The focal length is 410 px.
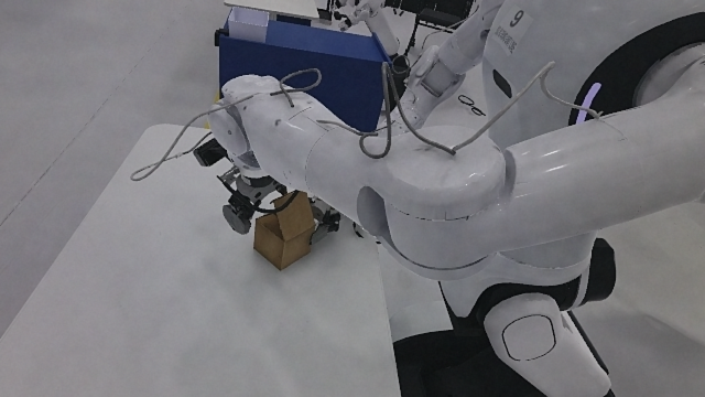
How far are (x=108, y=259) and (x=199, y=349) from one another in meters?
0.260

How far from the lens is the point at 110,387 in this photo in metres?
0.569

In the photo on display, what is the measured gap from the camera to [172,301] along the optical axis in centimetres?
69.5

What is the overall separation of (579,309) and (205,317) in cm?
181.6

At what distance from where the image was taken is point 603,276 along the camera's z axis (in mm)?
784

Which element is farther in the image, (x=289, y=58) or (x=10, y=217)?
(x=10, y=217)

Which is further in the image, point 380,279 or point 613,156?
point 380,279

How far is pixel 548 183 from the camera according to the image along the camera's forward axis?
307 millimetres

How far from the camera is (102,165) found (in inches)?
80.98

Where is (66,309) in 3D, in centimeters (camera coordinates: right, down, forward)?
(-45.7, 17.7, 64.9)

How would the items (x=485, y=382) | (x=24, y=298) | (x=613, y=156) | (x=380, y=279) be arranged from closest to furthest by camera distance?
(x=613, y=156) → (x=380, y=279) → (x=485, y=382) → (x=24, y=298)

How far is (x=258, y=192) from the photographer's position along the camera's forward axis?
66.8cm

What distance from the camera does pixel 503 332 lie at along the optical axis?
742 mm

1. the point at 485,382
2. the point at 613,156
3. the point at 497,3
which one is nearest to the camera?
the point at 613,156

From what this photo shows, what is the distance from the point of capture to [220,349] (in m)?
0.644

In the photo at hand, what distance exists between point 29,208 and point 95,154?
1.526 feet

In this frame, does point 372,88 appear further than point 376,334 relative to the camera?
Yes

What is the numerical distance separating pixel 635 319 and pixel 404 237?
6.915 feet

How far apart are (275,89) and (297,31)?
1371 mm

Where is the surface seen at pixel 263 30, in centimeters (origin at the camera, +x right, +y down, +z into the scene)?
(-31.5, -59.7, 144.5)

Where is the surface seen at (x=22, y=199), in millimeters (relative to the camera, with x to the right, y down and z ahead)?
(-1443, 2, 1777)

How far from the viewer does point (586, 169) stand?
0.307 meters

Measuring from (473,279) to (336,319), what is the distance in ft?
0.827
